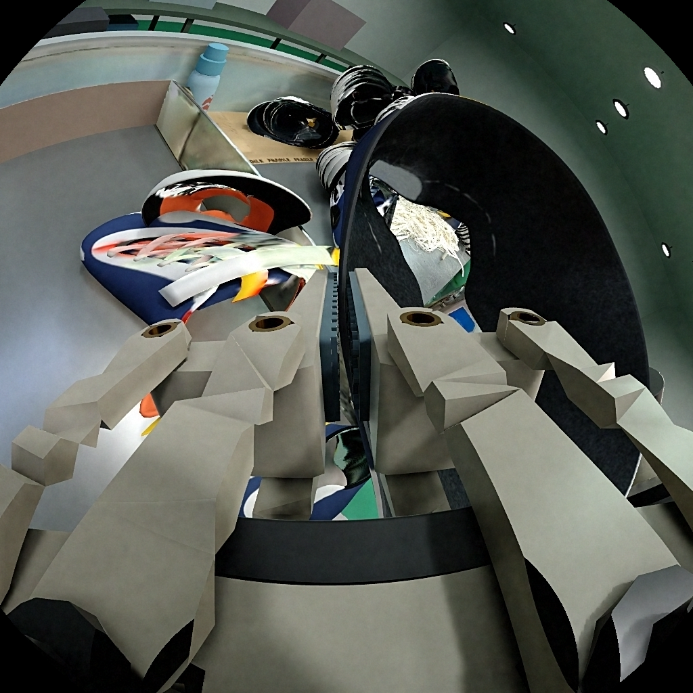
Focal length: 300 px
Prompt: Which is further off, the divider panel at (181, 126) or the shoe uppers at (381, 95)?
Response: The shoe uppers

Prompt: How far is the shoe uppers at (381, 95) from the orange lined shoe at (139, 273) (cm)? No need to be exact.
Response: 81 centimeters

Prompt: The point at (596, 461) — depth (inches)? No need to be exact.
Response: 4 inches

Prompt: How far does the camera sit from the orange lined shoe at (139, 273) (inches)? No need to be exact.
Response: 11 inches

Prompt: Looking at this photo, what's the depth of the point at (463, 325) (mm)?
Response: 1436 millimeters

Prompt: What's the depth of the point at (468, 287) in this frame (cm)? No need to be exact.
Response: 19 centimeters

